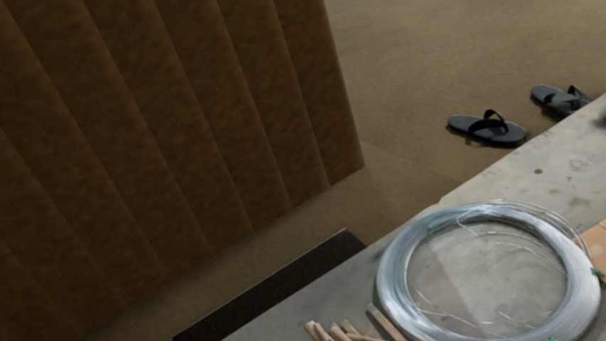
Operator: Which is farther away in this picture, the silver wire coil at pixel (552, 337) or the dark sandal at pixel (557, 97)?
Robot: The dark sandal
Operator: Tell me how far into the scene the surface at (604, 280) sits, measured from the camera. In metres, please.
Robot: 0.98 m
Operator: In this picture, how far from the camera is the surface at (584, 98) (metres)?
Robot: 1.73 m
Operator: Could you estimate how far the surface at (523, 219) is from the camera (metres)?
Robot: 1.14 m
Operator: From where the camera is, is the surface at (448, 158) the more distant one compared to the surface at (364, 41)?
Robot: No
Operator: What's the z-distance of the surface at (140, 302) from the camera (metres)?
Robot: 1.53 m
